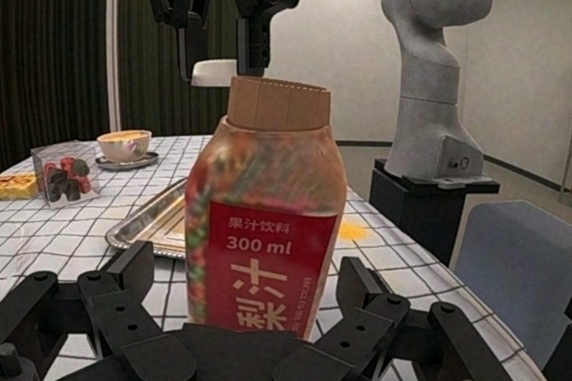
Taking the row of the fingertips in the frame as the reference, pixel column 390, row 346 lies below it.
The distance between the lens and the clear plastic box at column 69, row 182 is 45.0 centimetres.
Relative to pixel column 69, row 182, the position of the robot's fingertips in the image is lower.
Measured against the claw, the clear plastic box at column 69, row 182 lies left.
